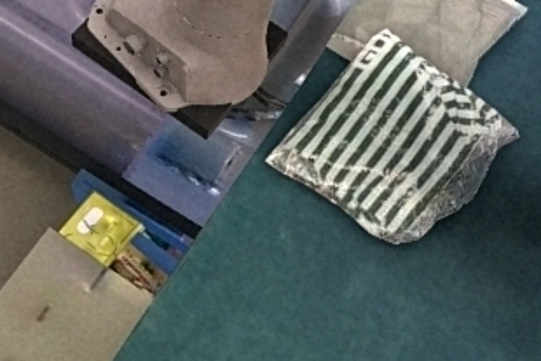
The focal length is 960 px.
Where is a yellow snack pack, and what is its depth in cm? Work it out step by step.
Position in the image: (88, 231)
Opposite edges: (76, 210), (125, 246)
Apparent size = sqrt((125 - 76)^2 + (246 - 210)^2) = 61 px
True size: about 10.3 cm
Distance = focal length * true size / apparent size = 960 * 10.3 / 61 = 162.1 cm
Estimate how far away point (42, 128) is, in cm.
170.5
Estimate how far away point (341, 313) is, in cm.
107.4
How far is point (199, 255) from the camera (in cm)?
107.7
